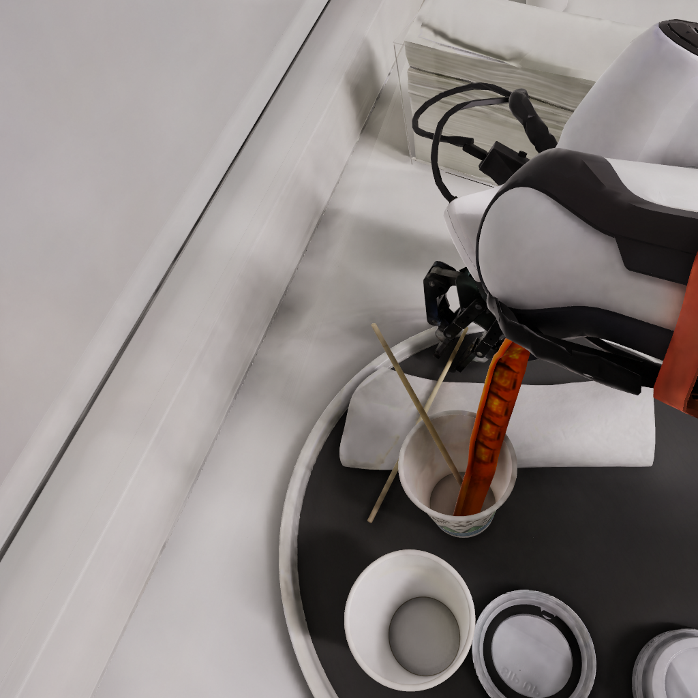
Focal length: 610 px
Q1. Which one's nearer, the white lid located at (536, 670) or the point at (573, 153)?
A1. Measured from the camera, the closer of the white lid located at (536, 670) and the point at (573, 153) is the point at (573, 153).

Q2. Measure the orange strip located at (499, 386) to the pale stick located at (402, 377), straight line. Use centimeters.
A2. The segment joining the orange strip located at (499, 386) and the pale stick located at (402, 377) has a length of 7.1 centimeters.

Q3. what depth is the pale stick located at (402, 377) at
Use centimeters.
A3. Seen from the camera, the pale stick located at (402, 377) lies at a depth of 45.8 centimeters.

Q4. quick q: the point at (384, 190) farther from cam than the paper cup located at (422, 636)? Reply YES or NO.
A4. YES

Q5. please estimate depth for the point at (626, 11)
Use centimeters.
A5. The range from the camera to the point at (626, 11) is 89.9 centimeters.

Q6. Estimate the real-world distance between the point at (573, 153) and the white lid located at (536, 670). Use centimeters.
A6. The Euclidean distance from the point at (573, 153) to the white lid located at (536, 670) measures 39.6 centimeters.

